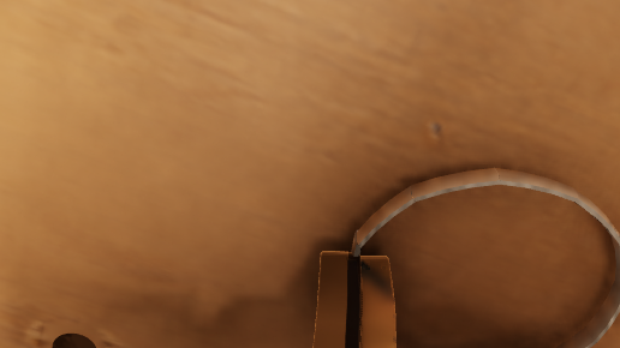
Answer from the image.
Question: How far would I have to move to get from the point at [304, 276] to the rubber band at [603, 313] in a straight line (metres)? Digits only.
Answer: 0.055

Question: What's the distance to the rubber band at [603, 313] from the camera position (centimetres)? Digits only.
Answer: 11.7

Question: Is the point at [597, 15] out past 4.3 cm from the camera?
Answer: yes

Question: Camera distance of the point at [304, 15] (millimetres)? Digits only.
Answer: 95

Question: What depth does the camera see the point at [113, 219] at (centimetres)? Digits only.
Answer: 11.7

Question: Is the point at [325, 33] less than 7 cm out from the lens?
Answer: no

